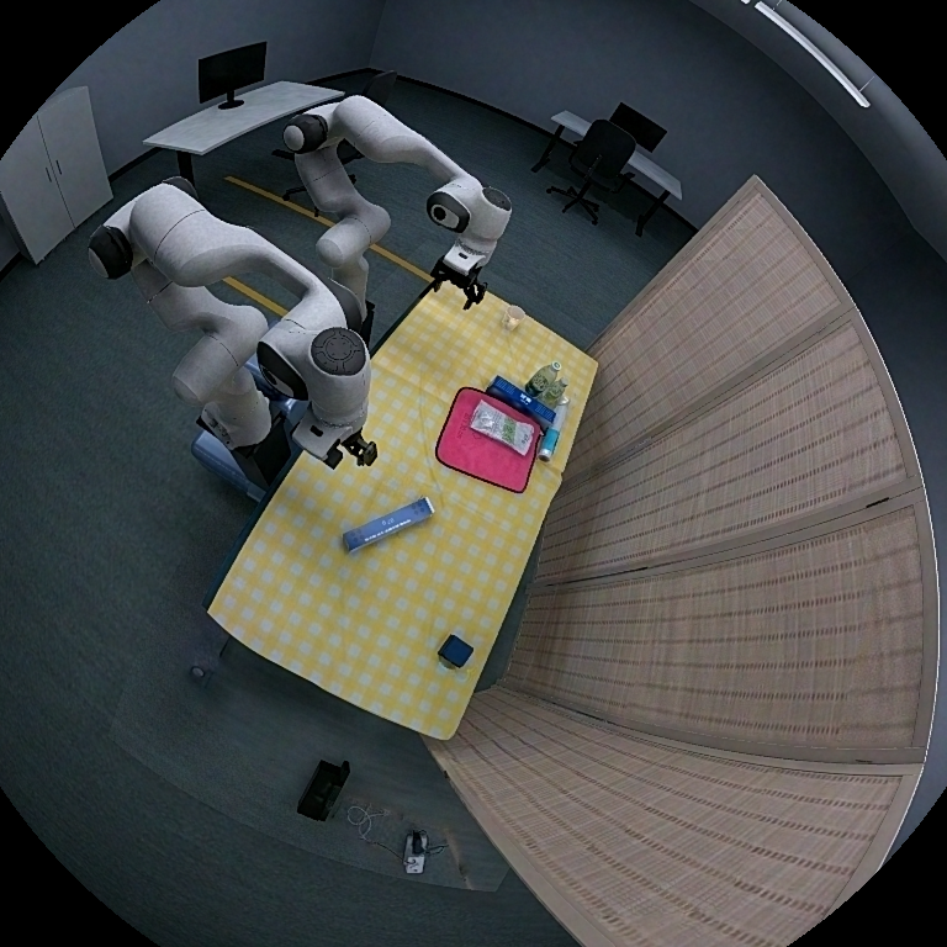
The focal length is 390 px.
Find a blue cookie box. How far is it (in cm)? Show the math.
Position in the image: (414, 512)
Endpoints: (346, 544), (430, 504)
Apparent span = √((430 - 346)² + (544 - 504)²) = 93 px
Real span ≈ 24.4 cm
Depth = focal length · real span / apparent span = 390 · 24.4 / 93 = 102.3 cm
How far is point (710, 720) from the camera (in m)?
0.626
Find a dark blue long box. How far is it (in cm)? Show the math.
Position in the image: (501, 385)
Endpoints: (490, 382), (552, 421)
Apparent span = √((552 - 490)² + (421 - 382)²) = 73 px
Real span ≈ 24.2 cm
Depth = focal length · real span / apparent span = 390 · 24.2 / 73 = 129.3 cm
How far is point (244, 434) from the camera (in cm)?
90.5
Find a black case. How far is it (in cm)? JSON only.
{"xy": [324, 781], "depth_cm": 118.5}
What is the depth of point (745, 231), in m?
0.799
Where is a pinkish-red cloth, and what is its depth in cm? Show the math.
Position in the image: (455, 446)
Endpoints: (445, 421), (536, 457)
Apparent span = √((536 - 445)² + (457 - 421)²) = 98 px
Real span ≈ 31.0 cm
Depth = focal length · real span / apparent span = 390 · 31.0 / 98 = 123.4 cm
